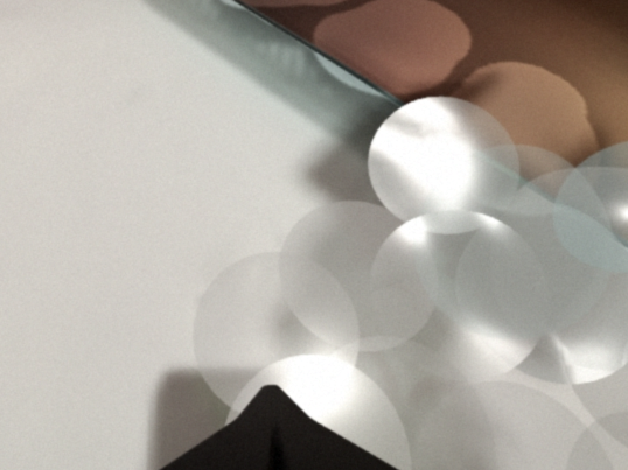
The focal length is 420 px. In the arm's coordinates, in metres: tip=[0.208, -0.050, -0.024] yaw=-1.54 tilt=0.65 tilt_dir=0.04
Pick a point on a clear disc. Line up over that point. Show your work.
Clear disc: pixel (517, 451)
Spot straight below the gripper: (269, 412)
Gap right in the image ≈ 0.077 m
Gap up in the image ≈ -0.011 m
Image right, in the arm's axes = (cos(yaw), sin(yaw)) = (cos(-1.54), sin(-1.54)) = (0.031, -1.000)
Image up, in the arm's axes = (-sin(yaw), cos(yaw)) = (1.000, 0.031)
Move = gap right × image right + gap up × image up = 0.077 × (0.031, -1.000) + (-0.011) × (1.000, 0.031) = (-0.009, -0.077) m
Goal = tip + move = (0.208, -0.050) + (-0.009, -0.077) = (0.199, -0.127) m
Length of the move = √((-0.009)² + (-0.077)²) = 0.078 m
Lined up to begin with (within 0.02 m)? 0.078 ≥ 0.02, so no
